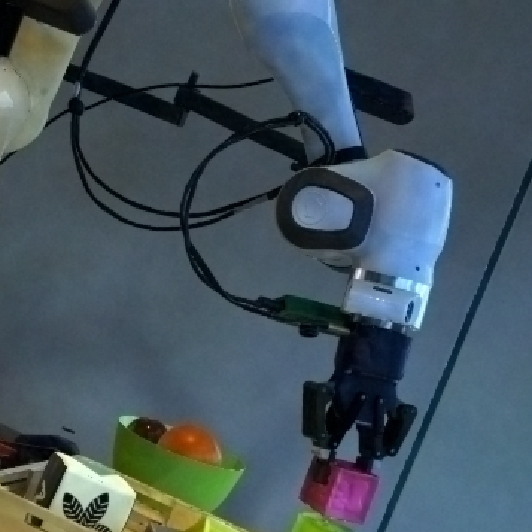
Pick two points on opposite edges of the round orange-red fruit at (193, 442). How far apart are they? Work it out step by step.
Actual size ≈ 6.3 cm
Edges: (165, 433), (220, 451)
Apparent size = √((220 - 165)² + (451 - 433)²) = 58 px
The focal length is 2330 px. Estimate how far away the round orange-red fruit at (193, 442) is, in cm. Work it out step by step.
Depth = focal length × actual size / apparent size = 2330 × 6.3 / 58 = 253.1 cm
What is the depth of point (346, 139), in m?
2.555
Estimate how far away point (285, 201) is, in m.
2.457
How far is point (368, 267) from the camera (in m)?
2.421
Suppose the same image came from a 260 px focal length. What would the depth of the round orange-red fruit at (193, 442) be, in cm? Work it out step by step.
Depth = focal length × actual size / apparent size = 260 × 6.3 / 58 = 28.2 cm
